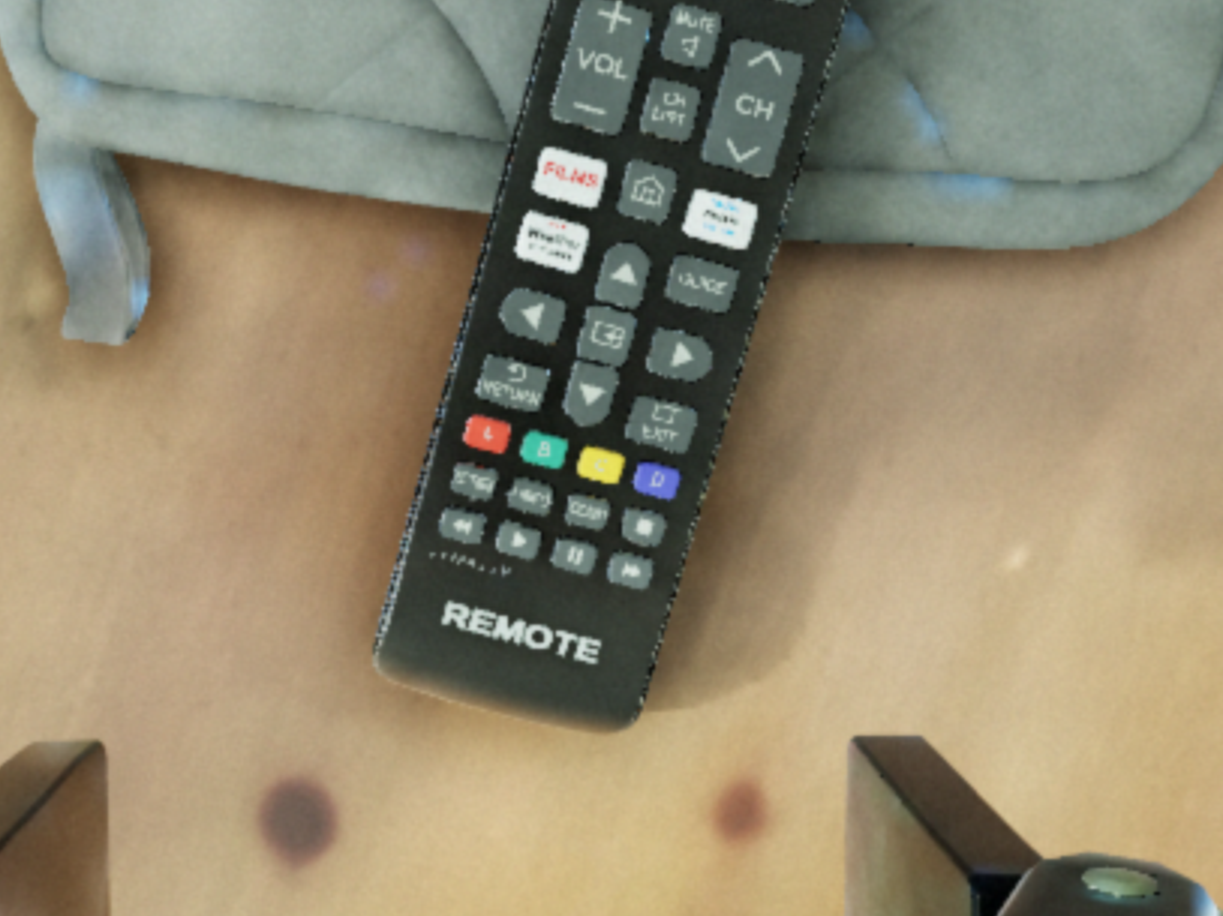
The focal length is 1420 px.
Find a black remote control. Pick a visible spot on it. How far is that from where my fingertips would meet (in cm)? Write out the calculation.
Where the fingertips would meet: pixel (477, 824), depth ≈ 14.5 cm
Black remote control: pixel (659, 94), depth ≈ 21.3 cm
Forward = object depth - fingertip depth = 21.3 - 14.5 = 6.8 cm
Right of the fingertips ≈ 2.6 cm
Down from the fingertips ≈ -9.0 cm
Total distance = √(forward² + right² + down²) = √(6.8² + 2.6² + (-9.0)²) = 11.6 cm
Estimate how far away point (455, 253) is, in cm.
24.3
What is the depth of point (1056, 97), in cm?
23.6
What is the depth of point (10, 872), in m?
0.11
